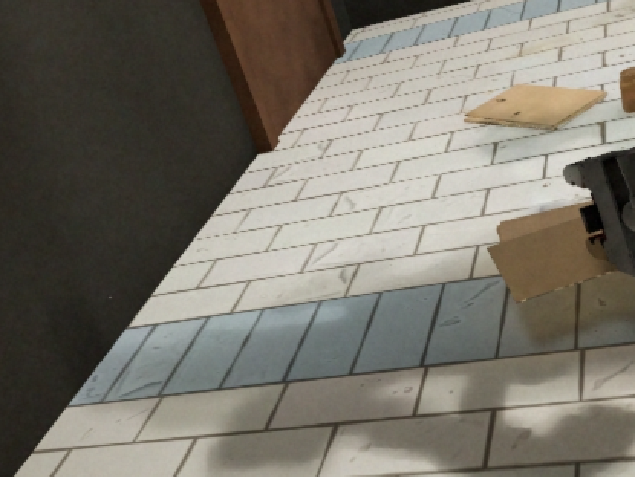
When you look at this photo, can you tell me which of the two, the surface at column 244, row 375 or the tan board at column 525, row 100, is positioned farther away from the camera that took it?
The tan board at column 525, row 100
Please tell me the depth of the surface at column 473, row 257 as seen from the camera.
~1.83 m
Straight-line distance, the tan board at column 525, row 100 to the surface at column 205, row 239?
~0.94 m
